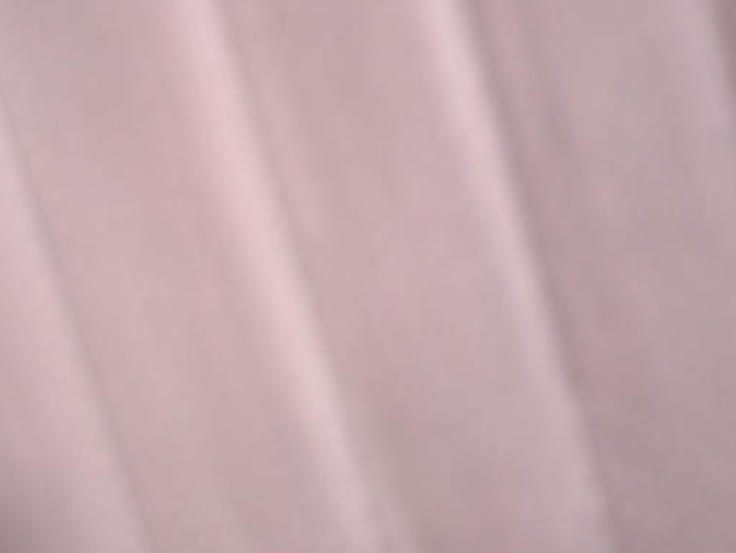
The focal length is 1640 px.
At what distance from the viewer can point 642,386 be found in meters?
0.170

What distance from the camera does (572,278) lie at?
0.547 ft

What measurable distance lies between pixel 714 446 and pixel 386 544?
35 mm

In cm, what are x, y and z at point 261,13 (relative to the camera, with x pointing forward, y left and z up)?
(15.6, 1.0, 2.5)

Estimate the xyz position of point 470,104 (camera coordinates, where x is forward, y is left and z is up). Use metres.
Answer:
(0.161, -0.010, 0.017)

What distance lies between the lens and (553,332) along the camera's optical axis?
16.9 cm

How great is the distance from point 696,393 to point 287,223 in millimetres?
46

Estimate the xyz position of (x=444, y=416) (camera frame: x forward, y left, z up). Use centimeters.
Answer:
(16.8, -0.8, -1.4)

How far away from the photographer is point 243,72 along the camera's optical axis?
158mm

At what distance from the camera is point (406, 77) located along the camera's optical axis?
159mm

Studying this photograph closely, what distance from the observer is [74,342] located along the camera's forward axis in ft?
0.536

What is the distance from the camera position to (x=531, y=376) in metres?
0.169

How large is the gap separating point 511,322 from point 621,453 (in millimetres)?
19

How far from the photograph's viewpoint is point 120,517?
0.168 metres

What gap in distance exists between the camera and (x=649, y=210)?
16.5 centimetres
